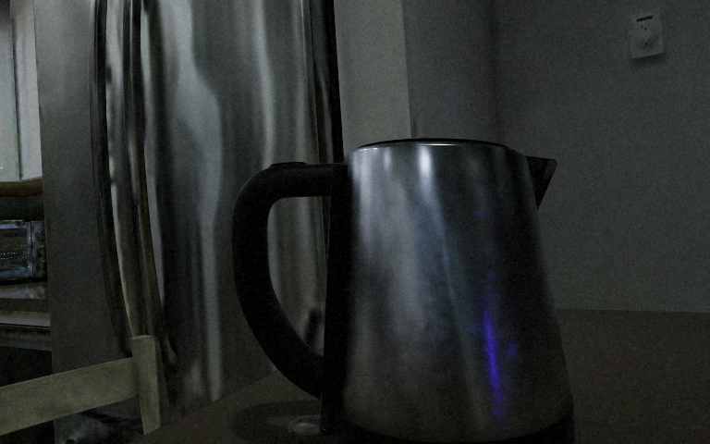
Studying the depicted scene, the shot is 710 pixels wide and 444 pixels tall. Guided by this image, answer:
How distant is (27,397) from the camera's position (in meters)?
0.46

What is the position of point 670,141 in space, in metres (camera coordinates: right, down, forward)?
(0.791, -0.203, 1.149)

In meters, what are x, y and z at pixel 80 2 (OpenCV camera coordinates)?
(-0.605, -0.485, 1.012)

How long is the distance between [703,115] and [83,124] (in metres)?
1.45

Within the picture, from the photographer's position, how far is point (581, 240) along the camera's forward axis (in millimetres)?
1246

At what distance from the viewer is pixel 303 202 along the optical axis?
0.72 meters

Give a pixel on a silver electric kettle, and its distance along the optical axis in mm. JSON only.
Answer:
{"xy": [433, 228], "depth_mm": 224}

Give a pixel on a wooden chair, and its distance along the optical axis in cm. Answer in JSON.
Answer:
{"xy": [72, 388], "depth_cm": 48.2}

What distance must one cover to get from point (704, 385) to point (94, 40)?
3.403 ft

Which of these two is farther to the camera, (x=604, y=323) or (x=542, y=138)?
(x=542, y=138)

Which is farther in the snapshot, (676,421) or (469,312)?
(676,421)

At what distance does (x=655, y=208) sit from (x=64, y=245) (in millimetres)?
1443

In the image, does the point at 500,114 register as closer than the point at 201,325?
No

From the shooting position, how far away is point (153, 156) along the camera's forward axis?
0.89 meters

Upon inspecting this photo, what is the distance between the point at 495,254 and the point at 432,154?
58 millimetres

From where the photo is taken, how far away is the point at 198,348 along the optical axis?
32.60 inches

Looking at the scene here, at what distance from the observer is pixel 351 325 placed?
0.25 metres

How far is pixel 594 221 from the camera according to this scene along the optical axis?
4.038 feet

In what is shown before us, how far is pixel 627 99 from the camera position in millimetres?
1192
